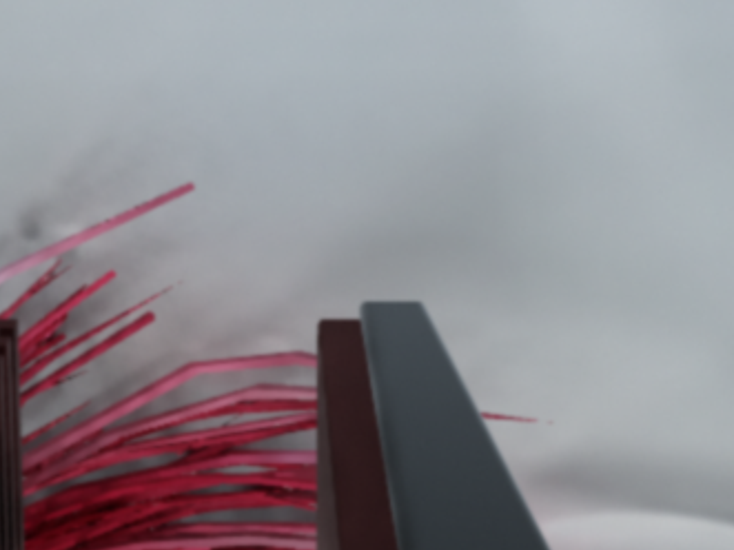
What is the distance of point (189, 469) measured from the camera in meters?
0.244

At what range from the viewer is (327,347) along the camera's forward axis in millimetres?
137

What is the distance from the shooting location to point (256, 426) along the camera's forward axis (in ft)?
0.775

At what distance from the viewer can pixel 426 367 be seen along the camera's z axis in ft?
0.427

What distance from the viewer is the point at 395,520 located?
0.352 feet

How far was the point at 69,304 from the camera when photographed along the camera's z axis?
227 mm
